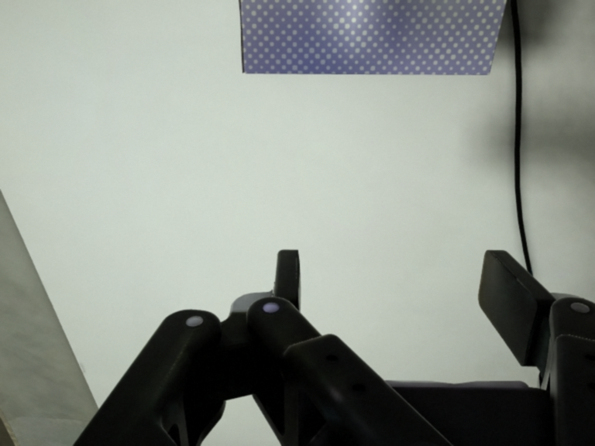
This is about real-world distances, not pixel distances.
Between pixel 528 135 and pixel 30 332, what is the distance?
1.740 feet

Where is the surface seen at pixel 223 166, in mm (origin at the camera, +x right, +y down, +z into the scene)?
(-61, -47, 379)

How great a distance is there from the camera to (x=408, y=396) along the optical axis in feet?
0.291

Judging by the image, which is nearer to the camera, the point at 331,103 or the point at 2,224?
the point at 331,103

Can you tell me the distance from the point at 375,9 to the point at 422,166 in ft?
0.658

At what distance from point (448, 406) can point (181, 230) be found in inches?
14.09

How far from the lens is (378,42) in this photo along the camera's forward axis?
20.1 centimetres

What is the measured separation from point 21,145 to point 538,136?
413 millimetres

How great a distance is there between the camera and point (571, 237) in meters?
0.412

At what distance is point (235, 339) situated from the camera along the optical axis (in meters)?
0.112

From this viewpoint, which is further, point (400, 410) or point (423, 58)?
point (423, 58)

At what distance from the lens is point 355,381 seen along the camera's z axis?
0.271ft

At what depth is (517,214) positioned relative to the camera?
400 mm

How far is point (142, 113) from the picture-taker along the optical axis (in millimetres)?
354

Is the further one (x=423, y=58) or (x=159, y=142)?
(x=159, y=142)

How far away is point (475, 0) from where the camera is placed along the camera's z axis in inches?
7.52

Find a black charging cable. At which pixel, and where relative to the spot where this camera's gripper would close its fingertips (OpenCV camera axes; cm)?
[517,141], offset (14.0, -8.0, 19.1)

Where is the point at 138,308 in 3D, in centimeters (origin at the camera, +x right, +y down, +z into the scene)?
(-16.4, 8.8, 47.2)
